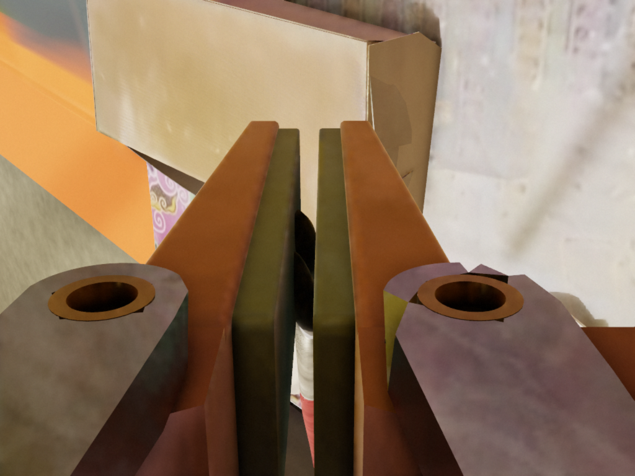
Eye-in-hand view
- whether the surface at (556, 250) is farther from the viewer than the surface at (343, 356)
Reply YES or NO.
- YES
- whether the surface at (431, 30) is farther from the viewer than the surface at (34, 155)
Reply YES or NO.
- NO
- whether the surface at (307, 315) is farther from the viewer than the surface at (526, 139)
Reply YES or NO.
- NO
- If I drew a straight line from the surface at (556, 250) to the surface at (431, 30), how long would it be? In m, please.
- 0.110 metres
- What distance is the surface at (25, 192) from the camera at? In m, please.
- 1.297 metres
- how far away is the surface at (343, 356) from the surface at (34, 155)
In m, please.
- 1.259 metres
